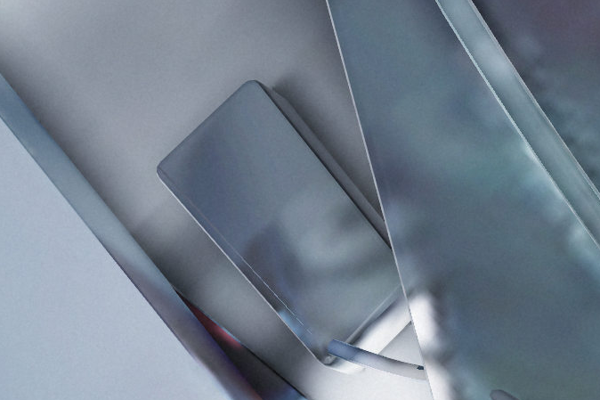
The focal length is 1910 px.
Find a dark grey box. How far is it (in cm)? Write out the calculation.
Pixel: (313, 286)
Edges: (205, 119), (394, 336)
Span in the image = sqrt((394 - 205)**2 + (336 - 119)**2) = 288 px
Actual span ~ 6.2 cm
Distance = focal length * actual span / span in the image = 1910 * 6.2 / 288 = 41.1 cm
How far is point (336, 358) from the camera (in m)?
0.40
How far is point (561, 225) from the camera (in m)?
0.36
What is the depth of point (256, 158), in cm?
40.6
